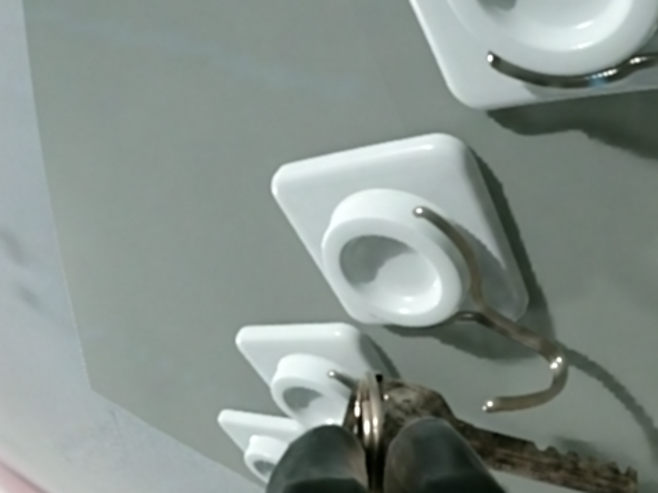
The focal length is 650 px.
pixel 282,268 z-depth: 149 millimetres
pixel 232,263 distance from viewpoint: 156 millimetres
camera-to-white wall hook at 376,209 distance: 110 millimetres
